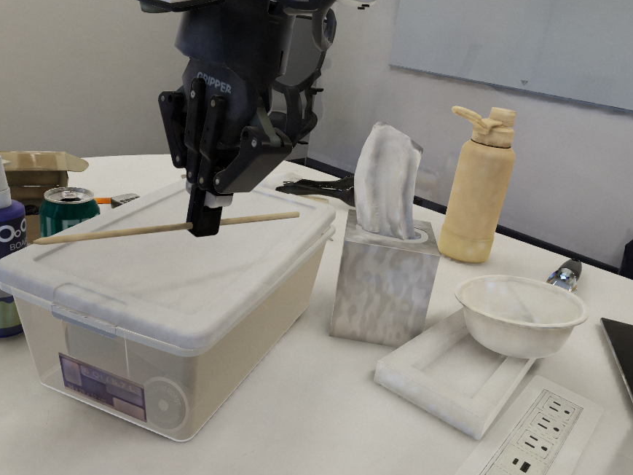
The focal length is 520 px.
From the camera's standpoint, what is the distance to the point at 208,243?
532mm

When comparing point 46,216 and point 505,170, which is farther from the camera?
point 505,170

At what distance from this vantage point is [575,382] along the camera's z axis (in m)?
0.618

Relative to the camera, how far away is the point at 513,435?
51.8 cm

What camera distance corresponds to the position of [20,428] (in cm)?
45.3

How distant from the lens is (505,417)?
540 millimetres

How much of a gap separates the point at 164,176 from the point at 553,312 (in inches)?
31.95

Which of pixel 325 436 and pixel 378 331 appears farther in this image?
pixel 378 331

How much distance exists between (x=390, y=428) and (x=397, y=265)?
7.00 inches

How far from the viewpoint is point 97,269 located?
45.8 centimetres

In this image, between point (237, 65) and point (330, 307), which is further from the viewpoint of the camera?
point (330, 307)

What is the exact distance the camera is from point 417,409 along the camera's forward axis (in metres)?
0.538

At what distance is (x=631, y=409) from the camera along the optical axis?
0.585 meters

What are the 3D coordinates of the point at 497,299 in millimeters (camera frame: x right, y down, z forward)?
(243, 84, 698)

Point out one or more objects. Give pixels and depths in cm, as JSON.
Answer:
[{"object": "white power strip", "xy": [510, 473], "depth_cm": 47.1}, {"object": "white bowl", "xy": [533, 321], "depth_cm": 68.0}, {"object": "grey tissue box", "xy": [364, 301], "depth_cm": 61.9}, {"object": "wooden chopstick", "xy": [63, 237], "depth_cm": 32.7}, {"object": "white tray", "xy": [434, 382], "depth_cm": 53.9}]

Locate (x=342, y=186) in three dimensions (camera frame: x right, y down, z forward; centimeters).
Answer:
(6.0, -11.5, 118.6)

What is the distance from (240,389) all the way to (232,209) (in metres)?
0.207

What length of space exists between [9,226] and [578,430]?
0.605 meters
